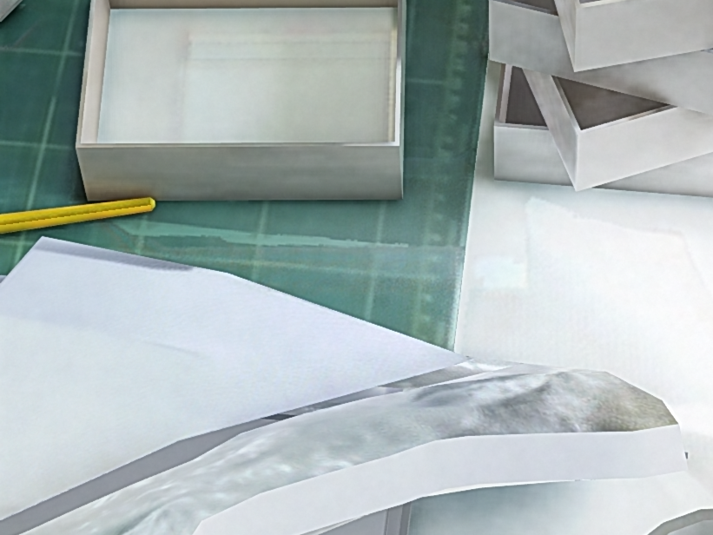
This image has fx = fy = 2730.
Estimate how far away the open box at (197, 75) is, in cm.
118.2
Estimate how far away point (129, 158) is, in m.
1.13
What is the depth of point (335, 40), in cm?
120.1
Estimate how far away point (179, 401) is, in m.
1.01
